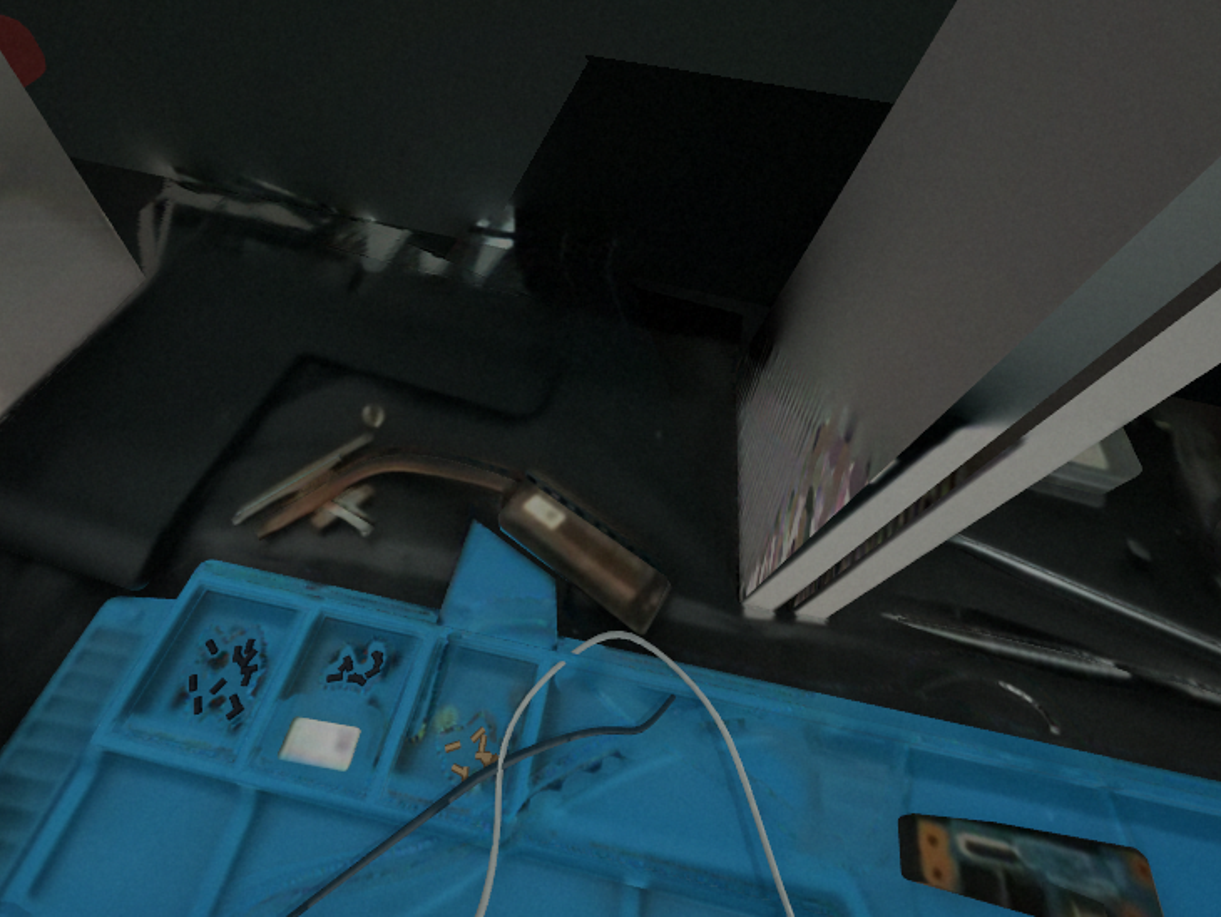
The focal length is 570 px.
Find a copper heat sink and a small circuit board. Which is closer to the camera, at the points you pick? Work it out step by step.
Copper heat sink: at (596, 576), depth ≈ 20.3 cm
Small circuit board: at (954, 867), depth ≈ 16.8 cm
Compare the depths: 16.8 < 20.3
Closer: small circuit board
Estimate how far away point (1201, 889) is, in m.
0.18
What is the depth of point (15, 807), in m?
0.15
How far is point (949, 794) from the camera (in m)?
0.18
